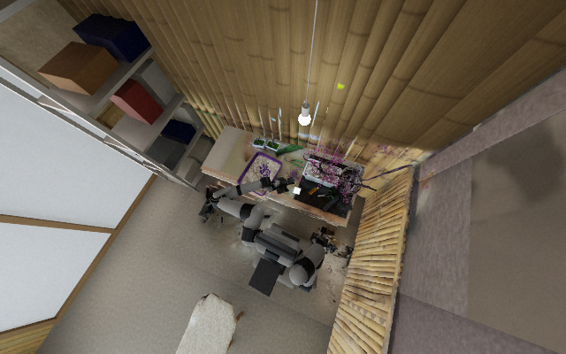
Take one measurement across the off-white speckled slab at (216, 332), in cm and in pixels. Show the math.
Real span ≈ 36.3 cm
Edges: (189, 321), (232, 339)
Apparent span = √((232 - 189)² + (339 - 321)²) = 47 px
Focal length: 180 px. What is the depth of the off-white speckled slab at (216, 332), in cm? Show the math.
Distance from the camera = focal length × real span / apparent span = 180 × 36.3 / 47 = 139.0 cm
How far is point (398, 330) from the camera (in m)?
0.948
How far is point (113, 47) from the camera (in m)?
1.108
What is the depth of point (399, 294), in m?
1.042
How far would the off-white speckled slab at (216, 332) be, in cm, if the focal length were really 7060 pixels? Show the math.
Distance from the camera = focal length × real span / apparent span = 7060 × 36.3 / 47 = 5452.7 cm
